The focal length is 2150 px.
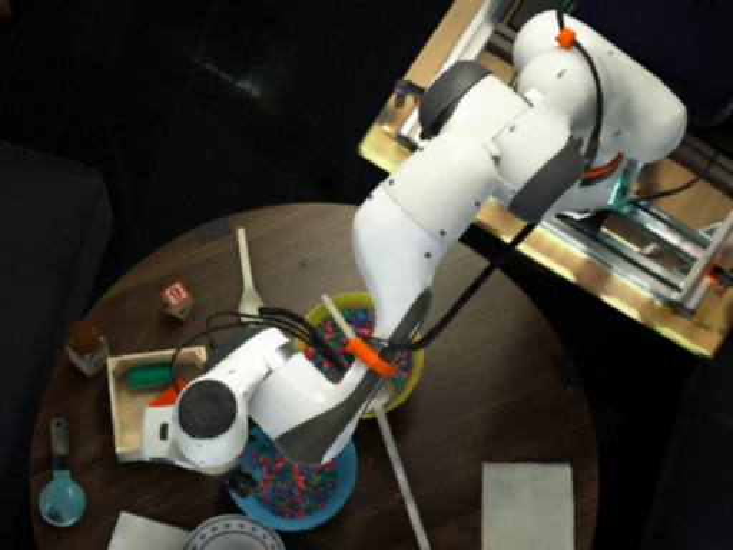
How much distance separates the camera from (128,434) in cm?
291.4

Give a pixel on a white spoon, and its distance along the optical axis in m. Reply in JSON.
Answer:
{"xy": [252, 301], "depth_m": 2.978}

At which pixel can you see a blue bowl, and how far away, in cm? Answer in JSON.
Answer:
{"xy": [249, 509], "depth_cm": 284.1}

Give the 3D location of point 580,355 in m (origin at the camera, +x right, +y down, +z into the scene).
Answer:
(0.404, 0.153, 4.057)

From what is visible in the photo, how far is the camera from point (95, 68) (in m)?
4.20

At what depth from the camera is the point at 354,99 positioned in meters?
4.20

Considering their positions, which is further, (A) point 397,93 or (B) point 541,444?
(A) point 397,93

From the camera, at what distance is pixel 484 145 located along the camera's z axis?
2494 mm

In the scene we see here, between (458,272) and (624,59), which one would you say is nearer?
(624,59)

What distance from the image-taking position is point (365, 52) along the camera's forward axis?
13.877ft

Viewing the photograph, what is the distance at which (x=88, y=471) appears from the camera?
2902 mm

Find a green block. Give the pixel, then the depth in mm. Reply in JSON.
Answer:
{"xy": [161, 378], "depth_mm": 2914}

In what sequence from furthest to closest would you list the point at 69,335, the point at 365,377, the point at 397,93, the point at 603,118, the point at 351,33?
the point at 351,33 > the point at 397,93 > the point at 69,335 > the point at 603,118 > the point at 365,377

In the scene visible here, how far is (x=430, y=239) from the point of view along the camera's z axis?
8.063ft

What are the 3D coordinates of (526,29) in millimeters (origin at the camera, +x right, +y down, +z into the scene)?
(210, -323, 2826)

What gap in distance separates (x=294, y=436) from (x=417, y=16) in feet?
6.29

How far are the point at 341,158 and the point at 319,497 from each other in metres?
1.38

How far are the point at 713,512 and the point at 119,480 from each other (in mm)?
1147

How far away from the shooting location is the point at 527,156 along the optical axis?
8.214ft

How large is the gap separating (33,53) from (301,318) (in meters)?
1.68
